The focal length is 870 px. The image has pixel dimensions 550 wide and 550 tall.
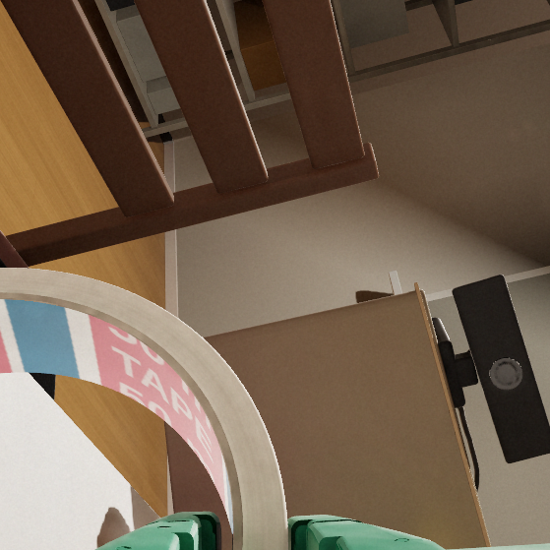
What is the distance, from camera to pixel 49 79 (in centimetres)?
82.1

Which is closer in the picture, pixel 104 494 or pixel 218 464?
pixel 218 464

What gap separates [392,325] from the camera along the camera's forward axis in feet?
1.563

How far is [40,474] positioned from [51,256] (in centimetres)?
72.8

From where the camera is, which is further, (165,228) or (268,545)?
(165,228)

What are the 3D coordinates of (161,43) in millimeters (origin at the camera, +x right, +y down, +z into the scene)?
(-106, -216, 805)

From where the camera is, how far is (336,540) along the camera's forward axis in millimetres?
103

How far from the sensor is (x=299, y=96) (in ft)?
2.872

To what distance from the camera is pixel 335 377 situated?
47.0 cm

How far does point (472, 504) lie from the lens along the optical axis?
431mm

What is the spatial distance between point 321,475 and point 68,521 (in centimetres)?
16.1

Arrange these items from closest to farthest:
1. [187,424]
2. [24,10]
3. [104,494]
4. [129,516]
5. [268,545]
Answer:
[268,545], [187,424], [104,494], [129,516], [24,10]

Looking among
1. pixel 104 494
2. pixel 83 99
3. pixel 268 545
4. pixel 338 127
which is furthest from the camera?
pixel 338 127

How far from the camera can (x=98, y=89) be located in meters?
0.838

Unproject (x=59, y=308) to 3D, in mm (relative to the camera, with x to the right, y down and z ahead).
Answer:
(-34, 5, 136)

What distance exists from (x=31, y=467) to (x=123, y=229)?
0.701 metres

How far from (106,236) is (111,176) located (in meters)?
0.091

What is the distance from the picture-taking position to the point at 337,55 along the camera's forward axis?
0.840 metres

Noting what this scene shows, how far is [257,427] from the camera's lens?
12.1 centimetres

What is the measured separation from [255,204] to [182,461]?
546mm

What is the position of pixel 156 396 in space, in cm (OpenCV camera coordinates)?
(-1.9, 1.9, 14.1)

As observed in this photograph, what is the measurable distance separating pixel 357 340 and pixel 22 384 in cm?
21.3

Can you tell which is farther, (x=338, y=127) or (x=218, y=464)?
(x=338, y=127)
